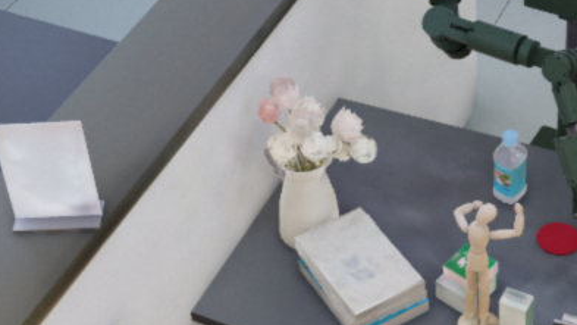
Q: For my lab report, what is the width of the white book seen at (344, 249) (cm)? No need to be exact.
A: ~16 centimetres
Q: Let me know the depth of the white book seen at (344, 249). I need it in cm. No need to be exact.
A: ~272 centimetres
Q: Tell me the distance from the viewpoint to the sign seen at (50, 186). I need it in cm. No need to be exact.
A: ~231 centimetres
